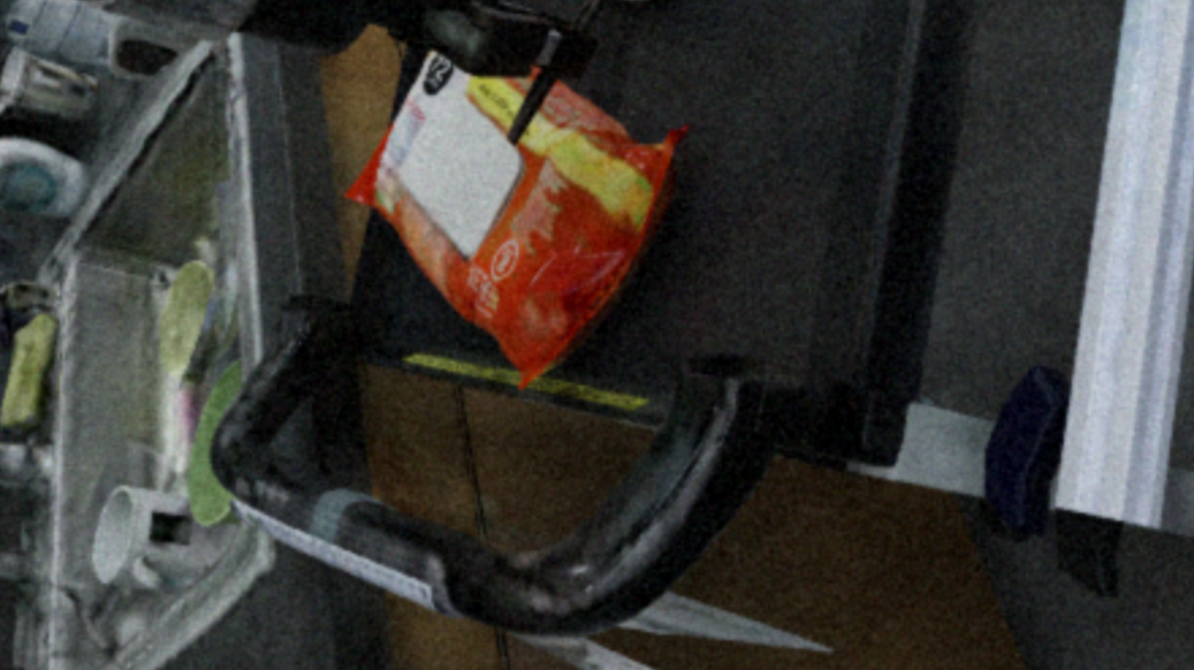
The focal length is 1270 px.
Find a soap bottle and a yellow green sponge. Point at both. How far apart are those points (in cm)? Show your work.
Soap bottle: at (6, 169), depth ≈ 131.0 cm
Yellow green sponge: at (25, 367), depth ≈ 128.9 cm
Offset in the image plane ≈ 20.3 cm
Depth offset = 131.0 − 128.9 = 2.1 cm
Straight-line distance = √(offset in the image plane² + depth offset²) = √(20.3² + 2.1²) = 20.4 cm
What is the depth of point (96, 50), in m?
1.285
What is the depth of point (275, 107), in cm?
101.0
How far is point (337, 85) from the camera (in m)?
1.091
